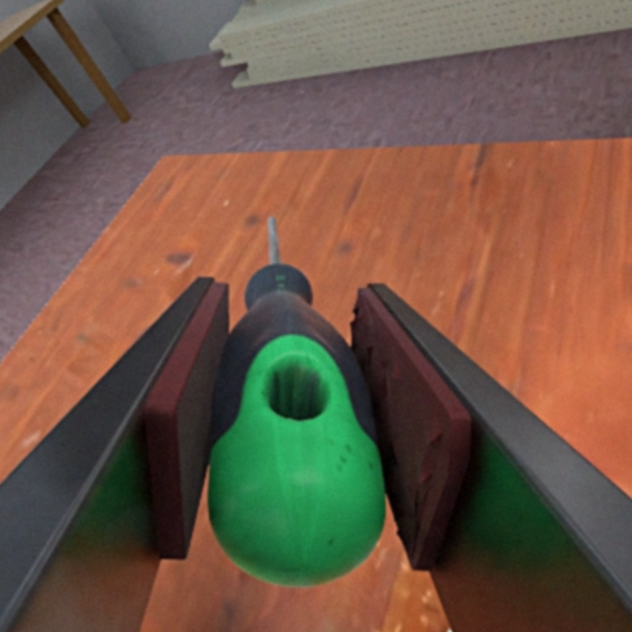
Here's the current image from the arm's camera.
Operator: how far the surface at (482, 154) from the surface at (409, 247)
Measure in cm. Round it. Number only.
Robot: 15
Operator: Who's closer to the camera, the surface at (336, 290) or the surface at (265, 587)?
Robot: surface at (265, 587)
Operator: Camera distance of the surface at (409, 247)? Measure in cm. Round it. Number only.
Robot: 42
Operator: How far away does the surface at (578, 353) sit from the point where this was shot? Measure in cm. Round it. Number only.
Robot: 32
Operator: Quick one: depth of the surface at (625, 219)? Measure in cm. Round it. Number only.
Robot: 37
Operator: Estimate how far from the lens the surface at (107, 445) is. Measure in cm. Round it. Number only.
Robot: 3
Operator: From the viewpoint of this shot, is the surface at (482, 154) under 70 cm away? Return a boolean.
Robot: True
